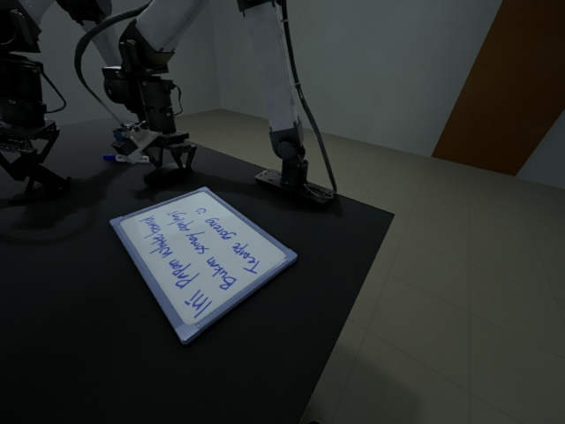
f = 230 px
lens-to-surface at (263,364) distance: 0.25 m
the small white whiteboard at (217,256) → the black eraser at (171,170) length: 0.31 m
nearer to lens (the black eraser at (171,170) / the small white whiteboard at (217,256)): the small white whiteboard
foreground pick, the surface at (290,113) vs the surface at (300,357): the surface at (300,357)
